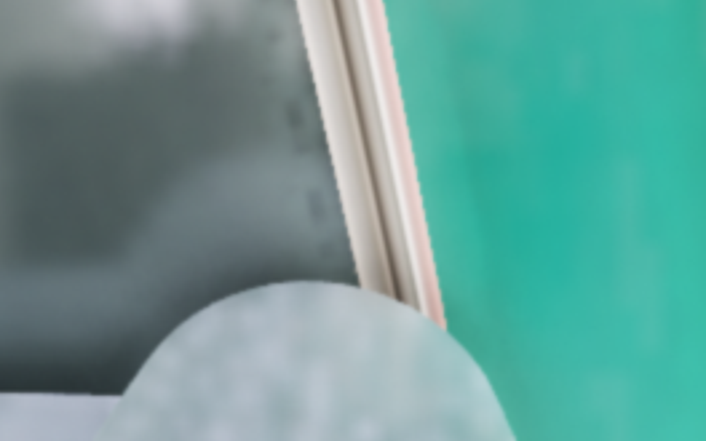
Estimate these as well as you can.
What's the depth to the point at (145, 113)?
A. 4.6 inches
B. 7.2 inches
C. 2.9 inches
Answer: A.
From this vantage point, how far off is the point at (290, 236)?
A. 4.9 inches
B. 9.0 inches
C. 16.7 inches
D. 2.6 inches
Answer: A.
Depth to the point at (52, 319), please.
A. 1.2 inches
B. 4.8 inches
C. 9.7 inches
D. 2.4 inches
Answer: B.
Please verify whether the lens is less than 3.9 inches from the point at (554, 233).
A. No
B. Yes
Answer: A.
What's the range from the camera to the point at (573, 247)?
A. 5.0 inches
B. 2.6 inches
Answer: A.
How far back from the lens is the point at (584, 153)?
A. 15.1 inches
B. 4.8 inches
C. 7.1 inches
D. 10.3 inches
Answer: B.
